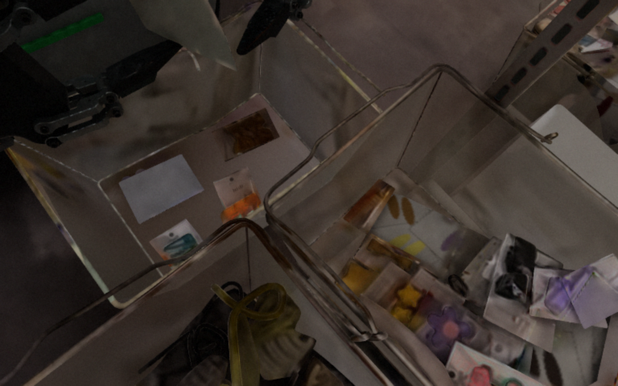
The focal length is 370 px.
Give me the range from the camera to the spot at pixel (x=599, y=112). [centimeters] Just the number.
57.9
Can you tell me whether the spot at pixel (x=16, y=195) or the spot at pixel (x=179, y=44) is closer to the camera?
spot at pixel (x=179, y=44)
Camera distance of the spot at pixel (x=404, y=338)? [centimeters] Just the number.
36.5
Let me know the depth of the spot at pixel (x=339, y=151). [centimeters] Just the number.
32.2
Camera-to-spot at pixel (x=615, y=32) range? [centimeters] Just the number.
60.4
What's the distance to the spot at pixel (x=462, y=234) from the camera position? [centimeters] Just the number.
45.3
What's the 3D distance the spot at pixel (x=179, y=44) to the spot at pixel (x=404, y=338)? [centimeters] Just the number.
32.6
